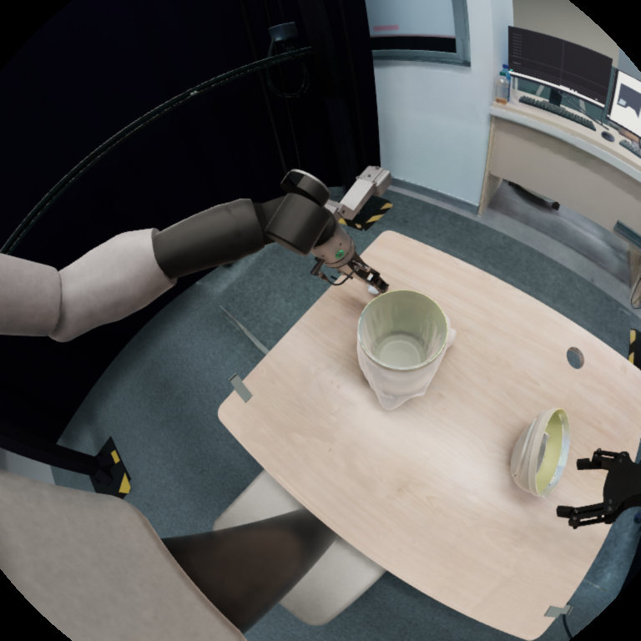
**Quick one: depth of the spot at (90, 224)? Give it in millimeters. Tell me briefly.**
Depth: 830 mm.

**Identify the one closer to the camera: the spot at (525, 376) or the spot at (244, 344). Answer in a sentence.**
That's the spot at (525, 376).

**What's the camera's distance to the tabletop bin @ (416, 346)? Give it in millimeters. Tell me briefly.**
Depth: 492 mm.

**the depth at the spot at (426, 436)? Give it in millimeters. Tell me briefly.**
Approximately 411 mm.

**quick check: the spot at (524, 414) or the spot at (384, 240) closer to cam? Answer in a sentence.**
The spot at (524, 414) is closer to the camera.

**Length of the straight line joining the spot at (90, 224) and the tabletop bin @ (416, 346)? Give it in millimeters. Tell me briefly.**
Roughly 1255 mm.

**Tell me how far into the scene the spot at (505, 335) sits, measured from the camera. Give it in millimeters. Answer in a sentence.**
It's roughly 468 mm from the lens.

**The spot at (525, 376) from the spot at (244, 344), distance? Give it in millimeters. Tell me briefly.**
Roughly 1169 mm.

